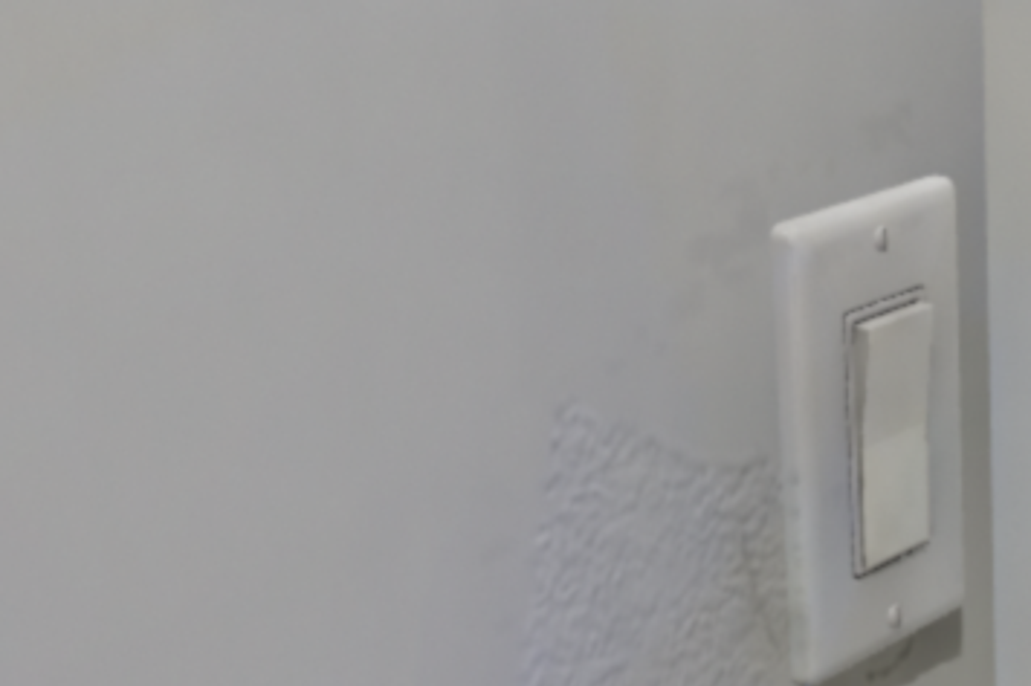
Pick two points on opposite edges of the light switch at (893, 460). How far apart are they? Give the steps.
Actual size ≈ 6.2 cm
Edge pixels: (893, 310), (893, 555)
Size in pixels = 555 - 310 = 245 px
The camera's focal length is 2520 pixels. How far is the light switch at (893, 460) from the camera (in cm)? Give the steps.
Distance from the camera = focal length · actual size / size in pixels = 2520 · 6.2 / 245 = 63.8 cm
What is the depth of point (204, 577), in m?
0.45
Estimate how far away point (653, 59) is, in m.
0.53
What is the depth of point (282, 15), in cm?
44.4
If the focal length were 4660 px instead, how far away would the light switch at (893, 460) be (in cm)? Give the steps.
Distance from the camera = focal length · actual size / size in pixels = 4660 · 6.2 / 245 = 117.9 cm
